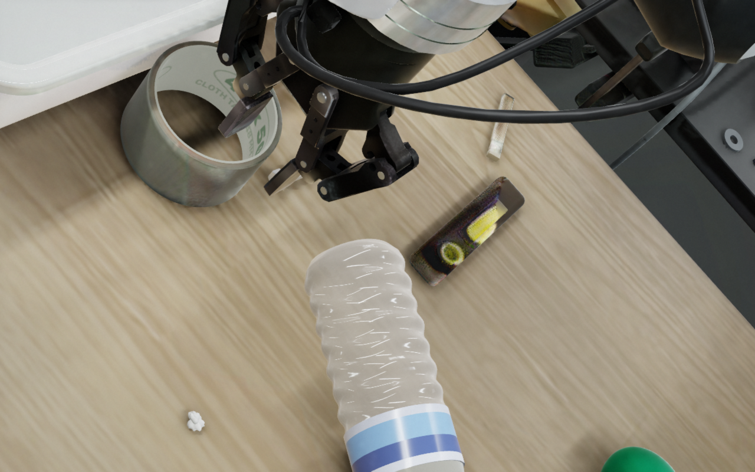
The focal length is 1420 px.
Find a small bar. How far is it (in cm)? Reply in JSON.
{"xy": [495, 138], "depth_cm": 99.3}
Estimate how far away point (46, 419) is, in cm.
73.9
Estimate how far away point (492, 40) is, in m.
1.049
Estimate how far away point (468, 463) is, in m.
0.859
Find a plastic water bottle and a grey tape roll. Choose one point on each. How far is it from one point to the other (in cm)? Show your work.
Plastic water bottle: at (423, 437), depth ≈ 77.4 cm
Grey tape roll: at (168, 163), depth ≈ 81.4 cm
Gap across the image ≈ 20.9 cm
Depth gap = 81.4 - 77.4 = 4.0 cm
Straight-line distance = √(gap across the image² + depth gap²) = √(20.9² + 4.0²) = 21.3 cm
